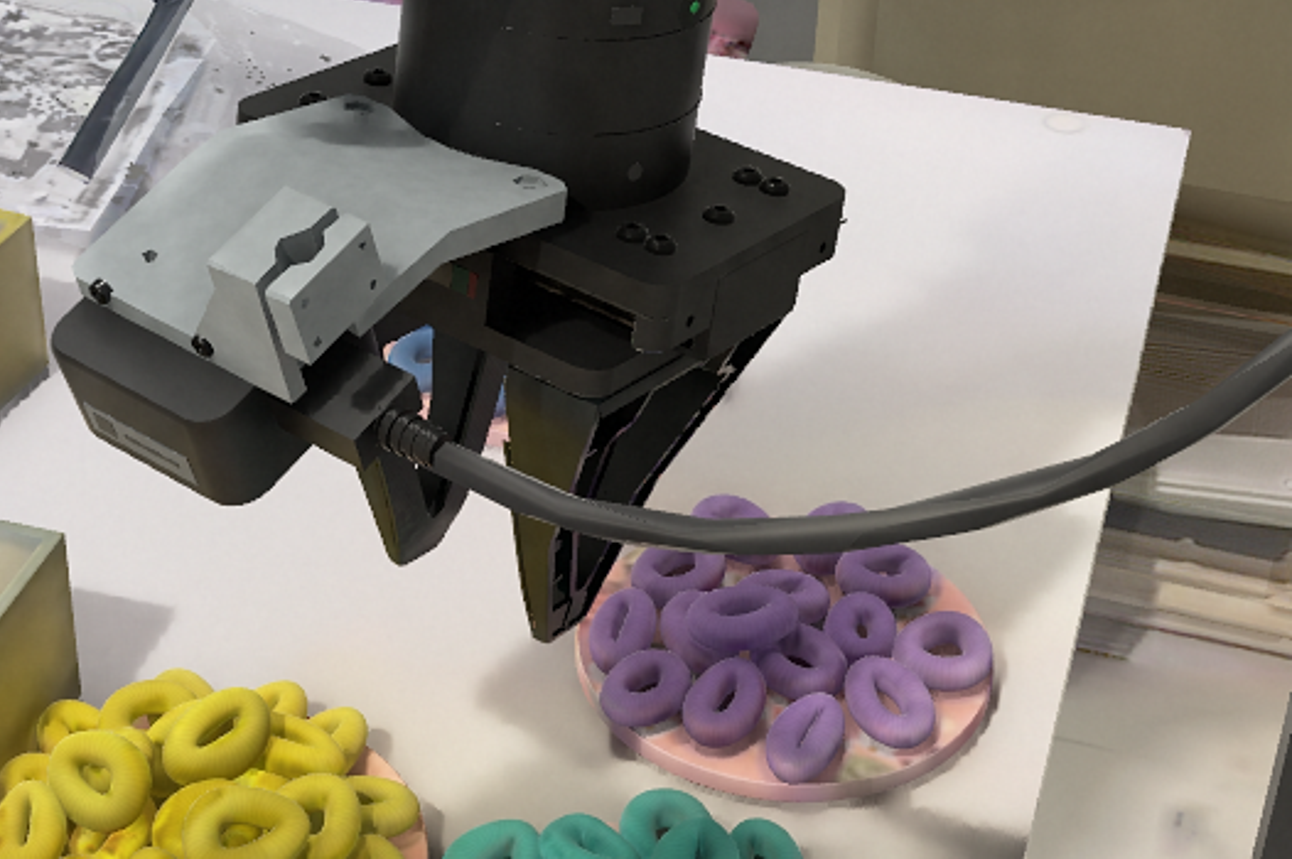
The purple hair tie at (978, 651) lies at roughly 60 centimetres from the camera.
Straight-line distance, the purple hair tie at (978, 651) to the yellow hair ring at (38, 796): 22 centimetres.
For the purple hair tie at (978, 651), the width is 2 centimetres.
